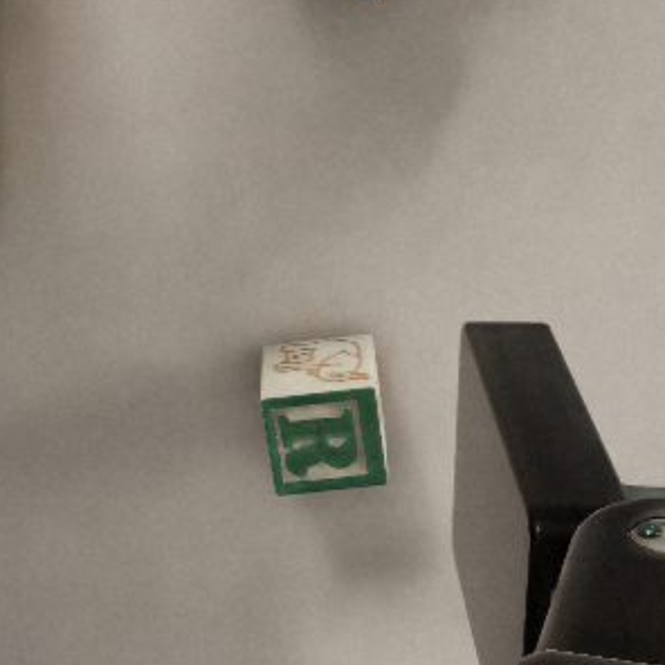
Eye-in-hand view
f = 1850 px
**Do you know how wide the lone letter block at x=315, y=414 is in cm?**
About 3.1 centimeters.

